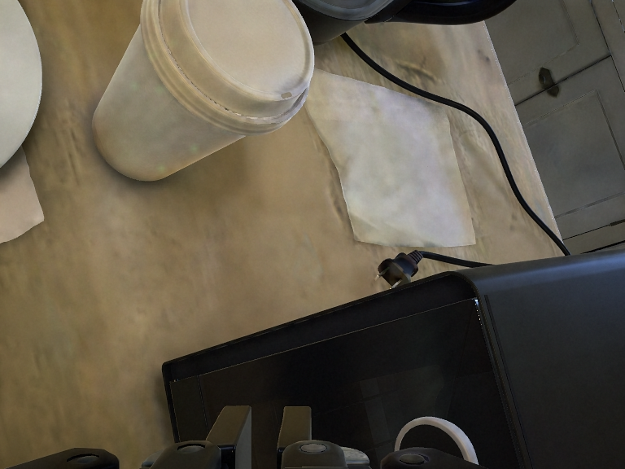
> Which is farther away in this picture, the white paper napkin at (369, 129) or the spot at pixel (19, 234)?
Probably the white paper napkin at (369, 129).
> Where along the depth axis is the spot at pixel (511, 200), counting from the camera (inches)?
Its depth is about 24.9 in.
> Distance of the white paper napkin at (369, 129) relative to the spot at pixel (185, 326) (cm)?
Somewhere around 23.5 cm.
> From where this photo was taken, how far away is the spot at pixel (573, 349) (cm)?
About 24.6 cm from the camera.
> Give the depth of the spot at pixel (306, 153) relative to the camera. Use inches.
19.0 in from the camera.
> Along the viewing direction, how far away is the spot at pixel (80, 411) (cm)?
Estimated at 33.1 cm.
